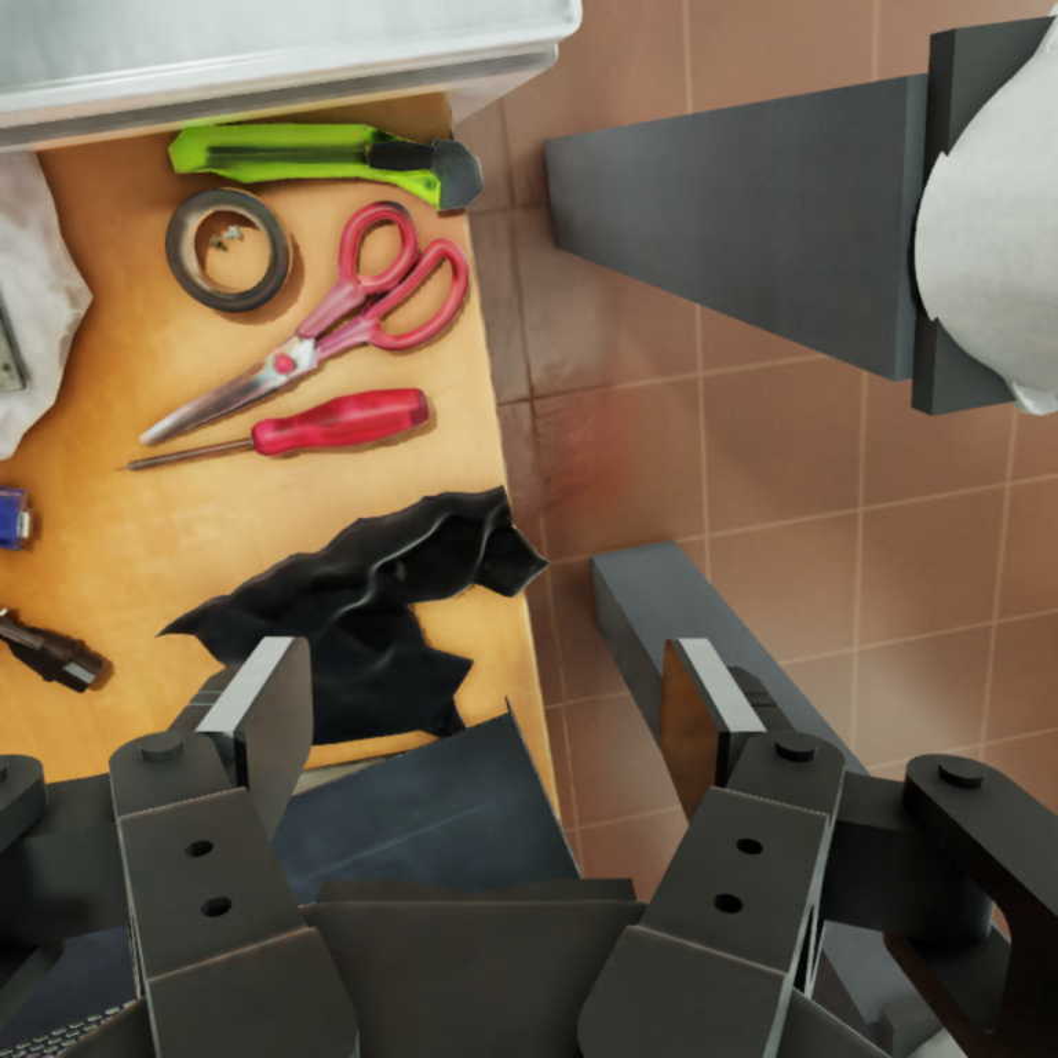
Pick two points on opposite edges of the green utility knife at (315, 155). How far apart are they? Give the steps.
Physical size ~ 14.9 cm
Edges: (179, 135), (481, 180)
Size in the image = sqrt((481 - 179)**2 + (180 - 135)**2) = 305 px
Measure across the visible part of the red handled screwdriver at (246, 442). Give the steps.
Physical size ~ 18.0 cm
Edges: (114, 471), (428, 403)
Size in the image = sqrt((428 - 114)**2 + (471 - 403)**2) = 321 px
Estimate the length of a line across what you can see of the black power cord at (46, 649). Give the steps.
Physical size ~ 2.4 cm
Edges: (36, 673), (54, 633)
Size in the image = sqrt((54 - 36)**2 + (673 - 633)**2) = 44 px
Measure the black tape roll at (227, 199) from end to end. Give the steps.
Physical size ~ 6.1 cm
Edges: (165, 250), (291, 250)
Size in the image = 291 - 165 = 126 px
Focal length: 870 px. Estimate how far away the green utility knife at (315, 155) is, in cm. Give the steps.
Depth = focal length * physical size / size in the image = 870 * 14.9 / 305 = 42.5 cm
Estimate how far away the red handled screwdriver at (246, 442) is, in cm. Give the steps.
Depth = focal length * physical size / size in the image = 870 * 18.0 / 321 = 48.8 cm
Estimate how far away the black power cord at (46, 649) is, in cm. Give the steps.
Depth = focal length * physical size / size in the image = 870 * 2.4 / 44 = 47.5 cm
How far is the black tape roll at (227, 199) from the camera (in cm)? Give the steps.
Depth = focal length * physical size / size in the image = 870 * 6.1 / 126 = 42.1 cm
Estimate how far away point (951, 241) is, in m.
0.386
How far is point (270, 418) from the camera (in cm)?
48.5
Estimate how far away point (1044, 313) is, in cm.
35.7
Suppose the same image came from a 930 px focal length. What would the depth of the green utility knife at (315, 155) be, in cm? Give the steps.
Depth = focal length * physical size / size in the image = 930 * 14.9 / 305 = 45.4 cm
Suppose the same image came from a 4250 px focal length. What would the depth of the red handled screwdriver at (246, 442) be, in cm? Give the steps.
Depth = focal length * physical size / size in the image = 4250 * 18.0 / 321 = 238.3 cm
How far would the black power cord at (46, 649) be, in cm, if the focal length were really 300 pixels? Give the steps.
Depth = focal length * physical size / size in the image = 300 * 2.4 / 44 = 16.4 cm
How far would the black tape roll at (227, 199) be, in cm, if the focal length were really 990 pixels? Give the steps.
Depth = focal length * physical size / size in the image = 990 * 6.1 / 126 = 47.9 cm
